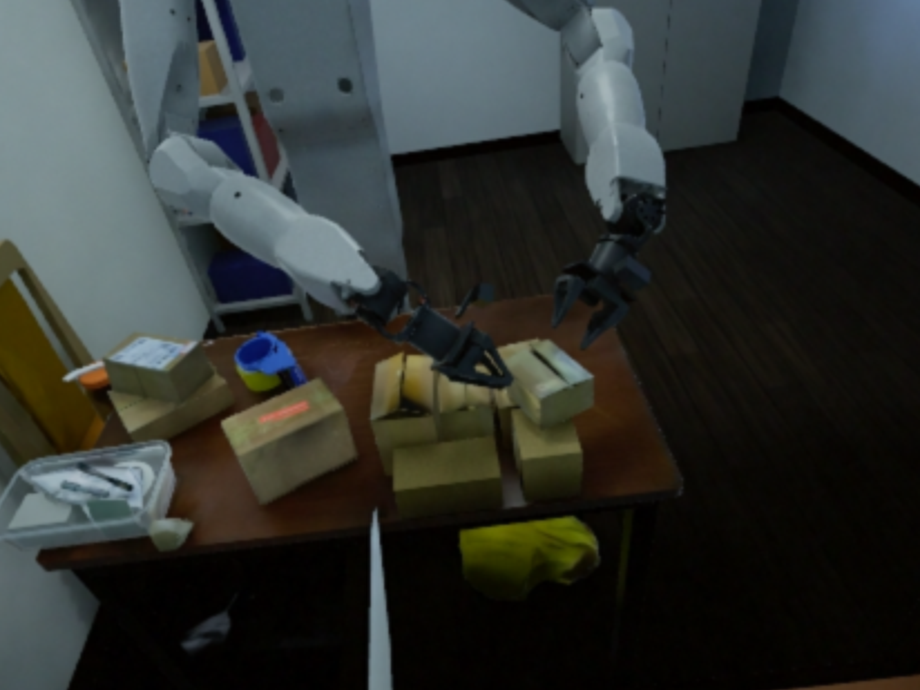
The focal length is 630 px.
[request] How far is the wooden chair at (10, 347) from where the picture was taken? No need to be exact.
[reply] 1.42 m.
[request] Looking at this photo, what's the depth of the clear plastic storage tub at (18, 485)? No need to be exact.
[reply] 1.02 m.
[request] How wide is the brown cardboard box at (304, 429)? No need to be exact.
[reply] 0.17 m.
[request] depth of the small box at (559, 447)
No need to be exact.
[reply] 0.88 m.
[request] I'd like to know the distance between the small box at (559, 447) and the clear plastic storage tub at (18, 485). No need to be exact.
[reply] 0.87 m.
